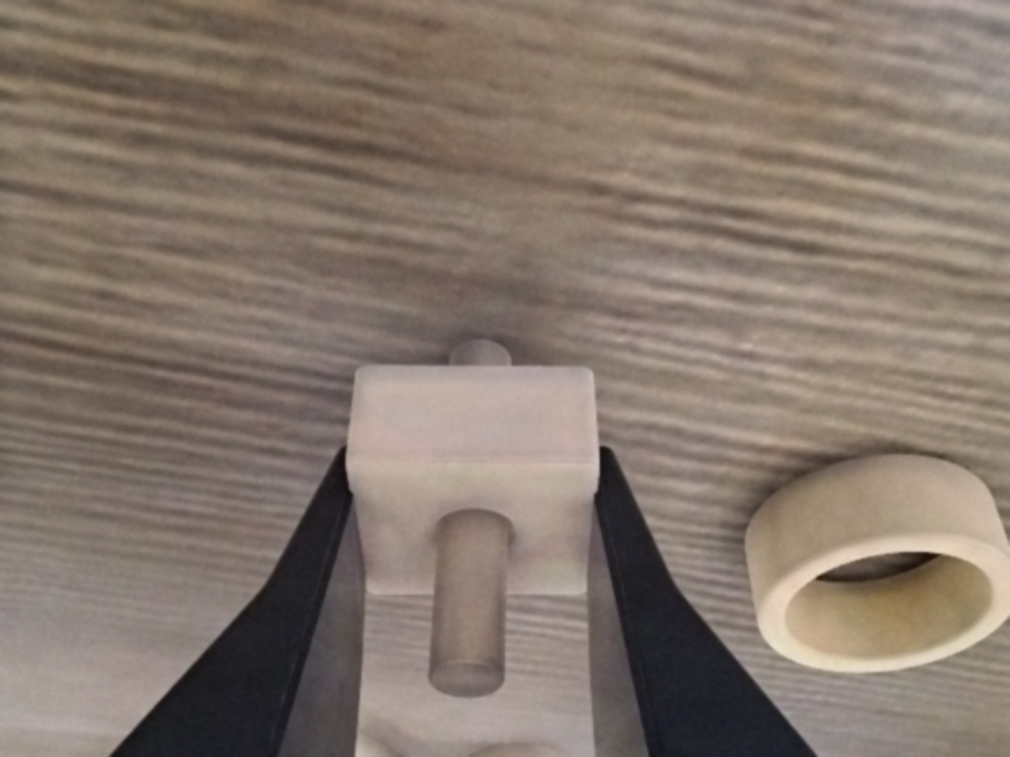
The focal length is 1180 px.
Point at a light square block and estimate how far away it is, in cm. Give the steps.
Position in the image: (441, 447)
Edge pixels: (349, 479), (598, 479)
Size in the image = 598 - 349 = 249 px
Real size ≈ 2.9 cm
Depth = focal length × real size / size in the image = 1180 × 2.9 / 249 = 13.7 cm
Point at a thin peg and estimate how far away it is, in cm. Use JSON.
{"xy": [466, 606], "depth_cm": 13.5}
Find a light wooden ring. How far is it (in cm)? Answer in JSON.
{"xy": [789, 552], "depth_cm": 18.0}
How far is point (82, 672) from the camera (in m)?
0.233
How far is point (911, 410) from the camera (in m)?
0.175
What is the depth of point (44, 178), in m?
0.143
